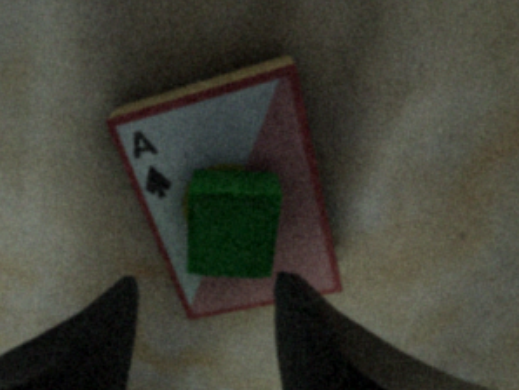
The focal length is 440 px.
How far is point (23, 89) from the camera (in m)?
0.167
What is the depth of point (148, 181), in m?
0.160
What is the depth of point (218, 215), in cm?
13.7
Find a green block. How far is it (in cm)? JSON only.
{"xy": [220, 202], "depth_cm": 13.8}
